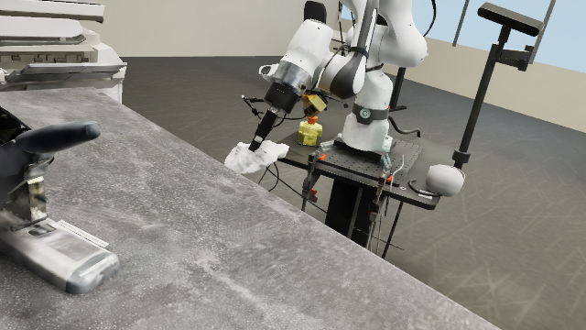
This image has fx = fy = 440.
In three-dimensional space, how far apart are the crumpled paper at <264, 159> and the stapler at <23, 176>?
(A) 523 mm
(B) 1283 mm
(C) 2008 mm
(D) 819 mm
(A)
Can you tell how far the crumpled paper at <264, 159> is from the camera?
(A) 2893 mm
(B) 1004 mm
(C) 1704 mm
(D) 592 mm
(B)
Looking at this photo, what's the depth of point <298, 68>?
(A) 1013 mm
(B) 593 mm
(A)
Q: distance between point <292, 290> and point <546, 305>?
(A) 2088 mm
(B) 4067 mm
(A)
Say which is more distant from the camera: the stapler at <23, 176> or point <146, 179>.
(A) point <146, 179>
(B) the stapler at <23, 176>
(A)
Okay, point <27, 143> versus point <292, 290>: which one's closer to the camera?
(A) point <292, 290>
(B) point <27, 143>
(B)
